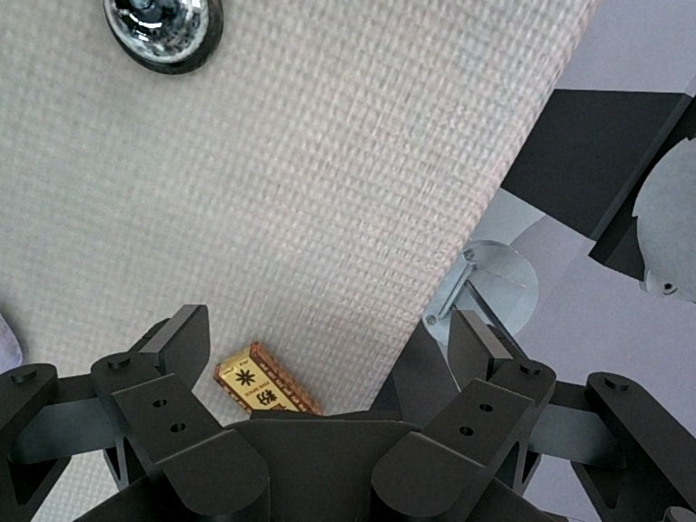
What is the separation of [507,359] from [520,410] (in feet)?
0.110

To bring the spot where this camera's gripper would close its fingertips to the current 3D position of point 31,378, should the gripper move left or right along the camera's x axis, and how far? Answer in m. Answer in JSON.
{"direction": "left", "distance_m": 0.064}

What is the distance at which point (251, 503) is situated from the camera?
0.054 m

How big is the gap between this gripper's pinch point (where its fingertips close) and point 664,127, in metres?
0.376

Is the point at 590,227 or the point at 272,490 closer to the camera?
the point at 272,490

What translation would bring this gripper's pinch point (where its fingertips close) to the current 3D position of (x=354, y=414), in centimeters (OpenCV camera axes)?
(0.8, 0.9, -6.6)

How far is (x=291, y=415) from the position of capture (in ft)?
0.285

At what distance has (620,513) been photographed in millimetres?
83

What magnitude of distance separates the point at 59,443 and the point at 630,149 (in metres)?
0.462

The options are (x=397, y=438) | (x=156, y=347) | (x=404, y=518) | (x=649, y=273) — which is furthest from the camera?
(x=649, y=273)

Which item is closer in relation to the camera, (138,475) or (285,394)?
(138,475)

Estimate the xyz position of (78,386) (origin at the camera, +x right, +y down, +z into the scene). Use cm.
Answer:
(-6.4, 3.0, 10.0)

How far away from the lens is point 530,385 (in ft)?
0.318

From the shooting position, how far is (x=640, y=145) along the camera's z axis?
378 millimetres

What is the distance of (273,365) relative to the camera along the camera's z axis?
1.359ft

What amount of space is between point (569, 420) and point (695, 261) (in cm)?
32.3

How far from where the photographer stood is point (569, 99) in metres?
0.505

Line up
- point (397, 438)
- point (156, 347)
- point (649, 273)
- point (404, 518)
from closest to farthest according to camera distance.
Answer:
point (404, 518) → point (397, 438) → point (156, 347) → point (649, 273)

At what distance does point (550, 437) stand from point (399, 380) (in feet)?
2.113

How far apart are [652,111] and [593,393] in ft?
1.291

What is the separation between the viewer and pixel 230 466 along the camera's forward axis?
0.060m

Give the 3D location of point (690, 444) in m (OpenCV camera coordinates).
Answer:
(0.065, 0.035, 0.079)

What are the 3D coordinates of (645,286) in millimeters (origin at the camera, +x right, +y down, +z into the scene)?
(281, 24, 394)

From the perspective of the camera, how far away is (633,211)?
37.3 cm

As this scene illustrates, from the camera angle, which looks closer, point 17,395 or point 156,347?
point 17,395

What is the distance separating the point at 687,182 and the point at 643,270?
0.304ft

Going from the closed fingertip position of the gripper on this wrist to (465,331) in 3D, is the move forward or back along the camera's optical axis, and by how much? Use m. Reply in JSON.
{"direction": "back", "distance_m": 0.023}
